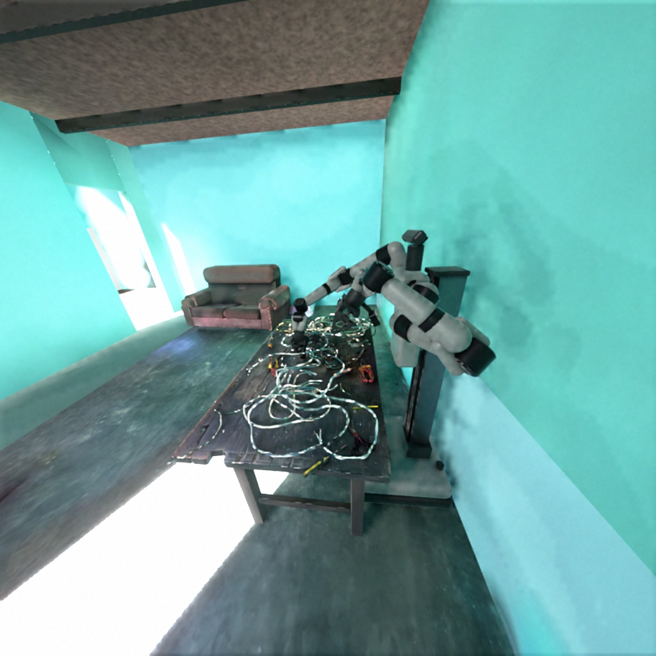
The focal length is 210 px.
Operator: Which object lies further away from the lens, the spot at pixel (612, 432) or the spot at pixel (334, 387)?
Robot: Checking the spot at pixel (612, 432) against the spot at pixel (334, 387), the farther from the camera turns out to be the spot at pixel (334, 387).
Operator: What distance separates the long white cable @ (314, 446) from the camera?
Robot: Seen from the camera, the long white cable @ (314, 446) lies at a depth of 0.645 m.
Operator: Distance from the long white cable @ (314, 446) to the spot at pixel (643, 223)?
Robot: The actual distance between the spot at pixel (643, 223) and the long white cable @ (314, 446) is close to 0.891 m.
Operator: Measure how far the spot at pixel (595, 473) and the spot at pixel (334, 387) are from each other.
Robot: The actual distance between the spot at pixel (595, 473) and the spot at pixel (334, 387) is close to 0.737 m.
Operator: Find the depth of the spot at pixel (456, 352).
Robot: The estimated depth of the spot at pixel (456, 352) from the camera is 0.461 m.
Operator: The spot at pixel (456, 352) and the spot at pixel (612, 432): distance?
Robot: In the real scene, the spot at pixel (456, 352) and the spot at pixel (612, 432) are separated by 0.377 m, point to point.
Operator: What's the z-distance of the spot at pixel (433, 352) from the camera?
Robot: Looking through the camera, the spot at pixel (433, 352) is about 0.580 m away.
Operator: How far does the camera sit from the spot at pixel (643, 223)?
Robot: The camera is separated from the spot at pixel (643, 223) by 0.404 m.
